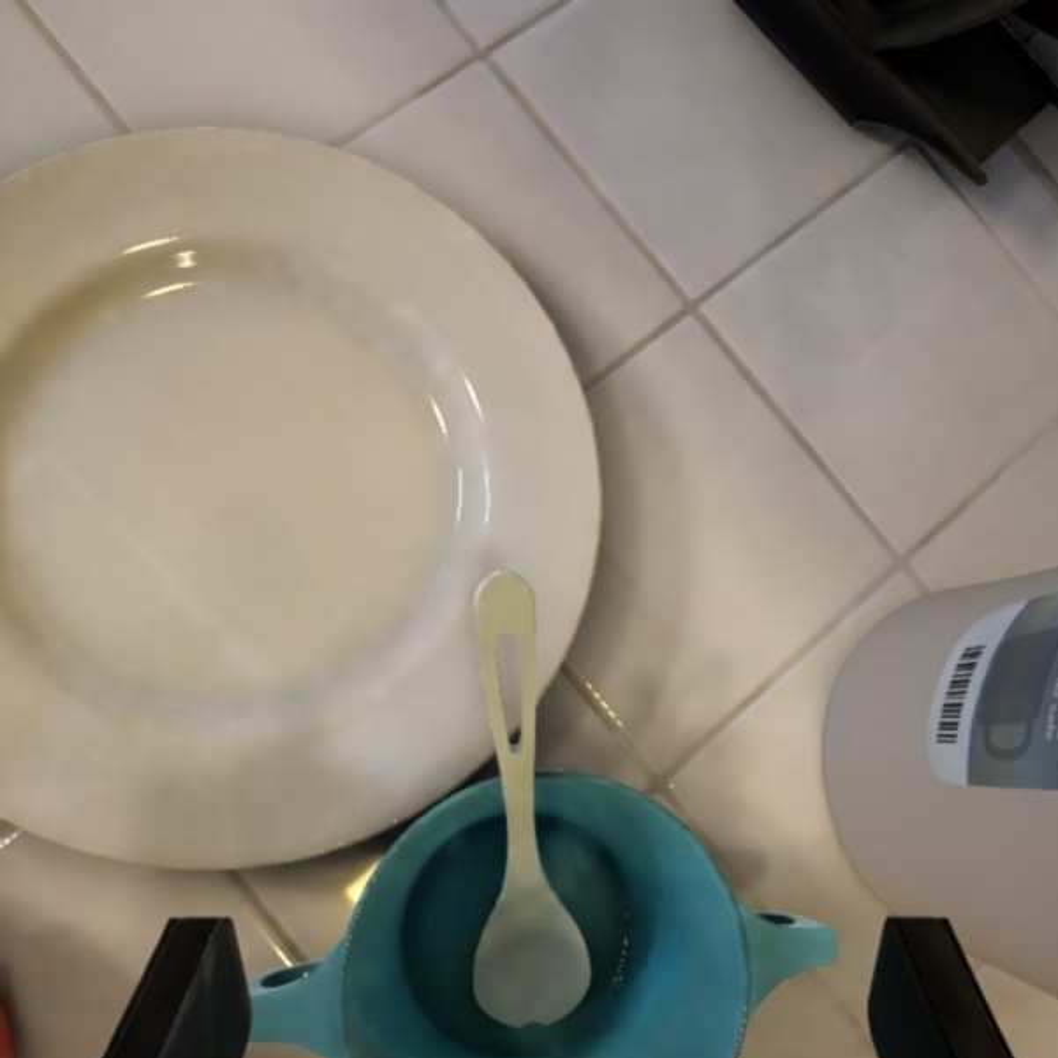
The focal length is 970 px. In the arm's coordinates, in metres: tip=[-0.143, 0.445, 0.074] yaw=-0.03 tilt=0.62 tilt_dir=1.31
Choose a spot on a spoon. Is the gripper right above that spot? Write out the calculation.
Spoon: pixel (521, 965)
Going straight down, the gripper lands at: (486, 810)
Offset right in the picture ≈ 0.011 m
Offset up in the picture ≈ -0.044 m
Picture right, in the arm's axes = (cos(yaw), sin(yaw)) = (cos(-0.03), sin(-0.03)) = (1.000, -0.030)
Picture up, in the arm's axes = (-sin(yaw), cos(yaw)) = (0.030, 1.000)
Move = offset right · picture right + offset up · picture up = 0.011 · (1.000, -0.030) + (-0.044) · (0.030, 1.000) = (0.010, -0.044) m
Goal = tip + move = (-0.143, 0.445) + (0.010, -0.044) = (-0.133, 0.401) m
Distance to move = √(0.010² + (-0.044)²) = 0.045 m
Lined up (within 0.02 m)? 0.045 ≥ 0.02, so no
